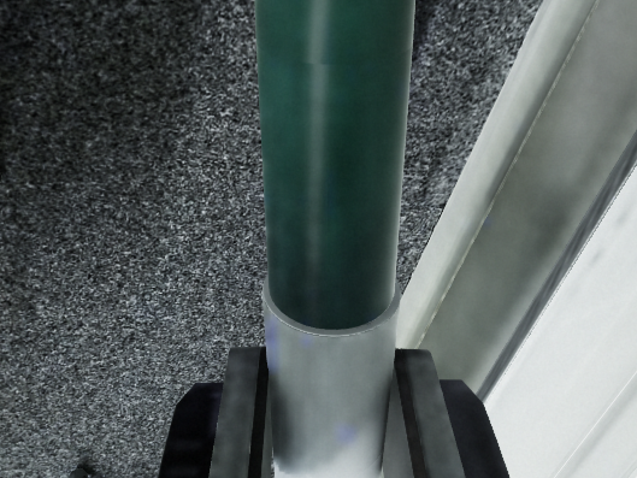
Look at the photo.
From where the picture was taken, the green capped white marker near x=332, y=418 is about 8.3 centimetres away.
In this photo, of the spot at pixel x=180, y=95 and the spot at pixel x=204, y=230, the more distant one is the spot at pixel x=204, y=230.
Comparing the spot at pixel x=608, y=195 and the spot at pixel x=429, y=360, the smaller distance from the camera belongs to the spot at pixel x=429, y=360.
The distance from the green capped white marker near x=332, y=418 to the spot at pixel x=180, y=95 is 80.1 centimetres.
The estimated depth of the spot at pixel x=352, y=381 from the camera is 7.9 centimetres.
The distance from the camera to the spot at pixel x=272, y=98 is 6.0 centimetres.
The scene depth at the spot at pixel x=588, y=226 is 19.8 centimetres.
